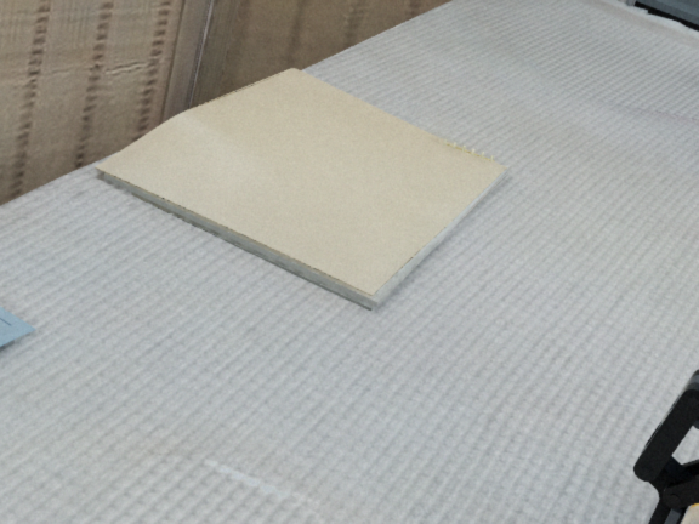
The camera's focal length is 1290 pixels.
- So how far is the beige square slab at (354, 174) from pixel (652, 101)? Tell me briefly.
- My estimate is 478 millimeters.
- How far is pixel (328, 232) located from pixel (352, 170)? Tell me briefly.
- My estimate is 110 millimeters.
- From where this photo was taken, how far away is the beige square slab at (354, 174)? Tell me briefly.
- Roughly 982 millimeters from the viewpoint.
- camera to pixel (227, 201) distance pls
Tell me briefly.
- 889 millimeters, roughly.
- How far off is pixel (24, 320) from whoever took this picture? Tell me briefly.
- Its depth is about 727 millimeters.
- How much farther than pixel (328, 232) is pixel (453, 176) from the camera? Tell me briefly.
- Approximately 141 millimeters.
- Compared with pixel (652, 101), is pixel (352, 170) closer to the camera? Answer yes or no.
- yes
